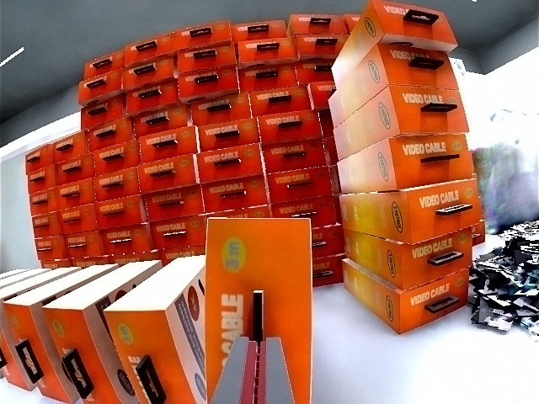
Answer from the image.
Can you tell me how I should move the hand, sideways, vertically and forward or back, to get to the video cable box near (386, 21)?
11.5 cm to the right, 21.9 cm up, 12.3 cm forward
